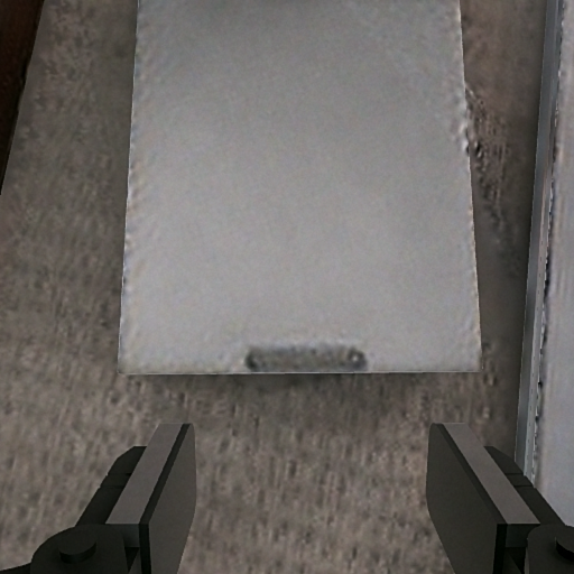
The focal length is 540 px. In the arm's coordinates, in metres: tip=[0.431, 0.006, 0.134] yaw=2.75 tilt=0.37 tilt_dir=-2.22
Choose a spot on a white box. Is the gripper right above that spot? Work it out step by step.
White box: pixel (320, 146)
Spot straight below the gripper: (287, 436)
Error right in the image ≈ 0.004 m
Error up in the image ≈ 0.081 m
Image right, in the arm's axes = (cos(yaw), sin(yaw)) = (cos(2.75), sin(2.75)) = (-0.924, 0.382)
Image up, in the arm's axes = (-sin(yaw), cos(yaw)) = (-0.382, -0.924)
Move = error right * image right + error up * image up = 0.004 * (-0.924, 0.382) + 0.081 * (-0.382, -0.924) = (-0.035, -0.073) m
Goal = tip + move = (0.431, 0.006) + (-0.035, -0.073) = (0.396, -0.067) m
Length of the move = sqrt((-0.035)^2 + (-0.073)^2) = 0.081 m
Lined up (within 0.02 m)? 0.081 >= 0.02, so no
